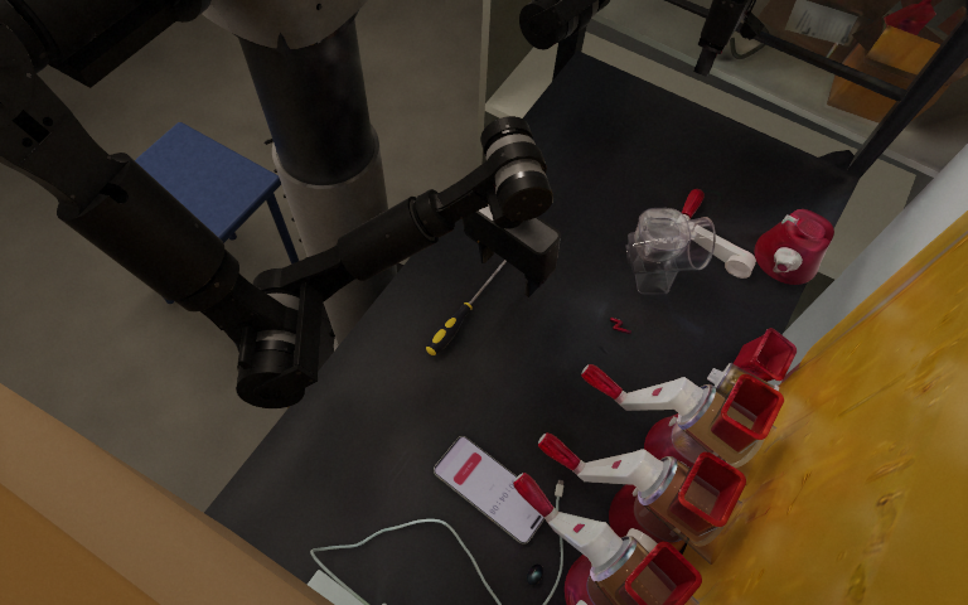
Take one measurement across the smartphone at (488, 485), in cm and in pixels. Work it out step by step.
True size: about 16.8 cm
Endpoints: (446, 451), (539, 526)
Size in the image = sqrt((539 - 446)^2 + (526 - 451)^2) = 119 px
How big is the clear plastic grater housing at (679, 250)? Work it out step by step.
True size: about 13.2 cm
Endpoints: (626, 250), (714, 250)
Size in the image = 714 - 626 = 88 px
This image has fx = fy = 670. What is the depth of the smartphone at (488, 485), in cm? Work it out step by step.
Distance = focal length * true size / size in the image = 670 * 16.8 / 119 = 94.6 cm
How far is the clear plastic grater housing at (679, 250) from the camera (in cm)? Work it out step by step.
Distance = focal length * true size / size in the image = 670 * 13.2 / 88 = 100.5 cm
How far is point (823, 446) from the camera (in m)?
0.70
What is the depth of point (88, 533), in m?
0.11
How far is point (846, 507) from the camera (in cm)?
55.7
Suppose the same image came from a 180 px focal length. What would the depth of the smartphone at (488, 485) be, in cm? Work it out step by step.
Distance = focal length * true size / size in the image = 180 * 16.8 / 119 = 25.4 cm
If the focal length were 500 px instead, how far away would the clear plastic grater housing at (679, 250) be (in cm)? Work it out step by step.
Distance = focal length * true size / size in the image = 500 * 13.2 / 88 = 75.0 cm
